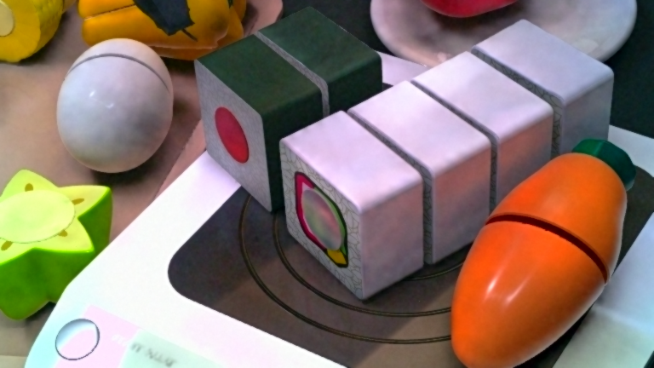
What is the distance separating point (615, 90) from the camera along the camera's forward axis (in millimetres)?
510

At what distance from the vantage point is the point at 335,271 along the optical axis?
0.39 m

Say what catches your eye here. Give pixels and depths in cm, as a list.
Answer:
- dark sushi roll (255, 84): 40.5 cm
- white sushi roll (347, 182): 37.1 cm

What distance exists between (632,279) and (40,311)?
0.18 m

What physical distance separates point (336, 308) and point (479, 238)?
0.154 ft

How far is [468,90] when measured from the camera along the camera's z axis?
39.8cm

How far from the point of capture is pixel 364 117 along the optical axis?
392 millimetres

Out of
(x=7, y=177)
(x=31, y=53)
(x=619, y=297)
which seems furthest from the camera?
(x=31, y=53)

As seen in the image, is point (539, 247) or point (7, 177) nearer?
point (539, 247)

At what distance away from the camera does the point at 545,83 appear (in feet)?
1.31

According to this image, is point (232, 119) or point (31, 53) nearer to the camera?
point (232, 119)

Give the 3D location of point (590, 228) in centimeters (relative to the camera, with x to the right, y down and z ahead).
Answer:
(6.7, 1.1, 36.0)

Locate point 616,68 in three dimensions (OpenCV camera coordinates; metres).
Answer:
(0.107, -0.043, 0.520)

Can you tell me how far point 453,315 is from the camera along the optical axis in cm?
35.8

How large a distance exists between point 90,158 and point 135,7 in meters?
0.07

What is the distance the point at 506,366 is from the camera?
35.2 centimetres

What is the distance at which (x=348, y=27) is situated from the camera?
549 millimetres

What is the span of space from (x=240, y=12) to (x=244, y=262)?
15.8cm
